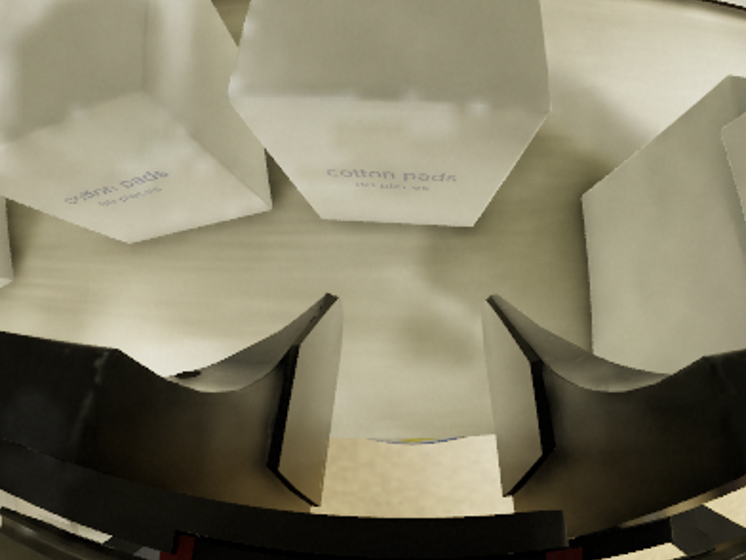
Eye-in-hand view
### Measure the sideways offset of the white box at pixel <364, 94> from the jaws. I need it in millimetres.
13 millimeters left, more or less.

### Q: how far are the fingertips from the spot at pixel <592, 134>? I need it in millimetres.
It's 181 millimeters.

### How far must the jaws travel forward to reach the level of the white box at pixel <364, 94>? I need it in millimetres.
Around 15 millimeters forward.

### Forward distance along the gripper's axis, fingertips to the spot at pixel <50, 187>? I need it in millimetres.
28 millimeters more.

